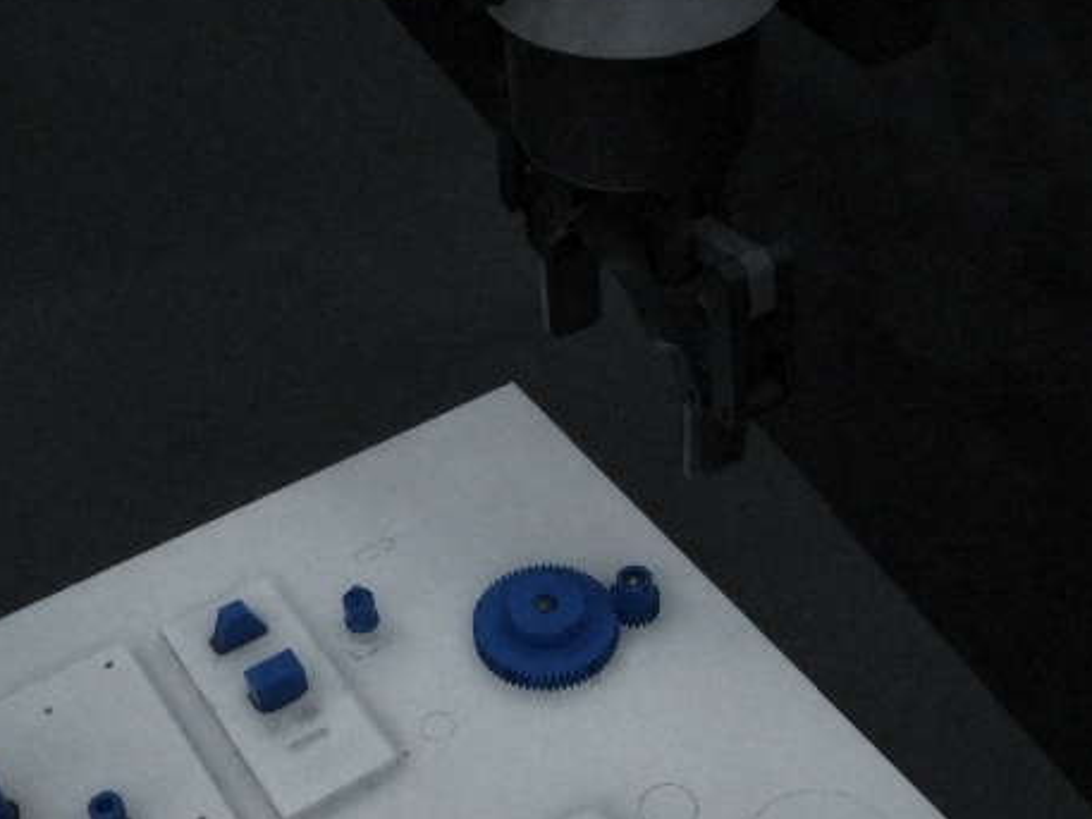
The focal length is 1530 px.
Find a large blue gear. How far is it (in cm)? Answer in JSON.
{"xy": [526, 633], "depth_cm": 62.9}
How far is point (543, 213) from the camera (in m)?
0.521
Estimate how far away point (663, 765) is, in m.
0.607
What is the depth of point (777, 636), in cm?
65.8
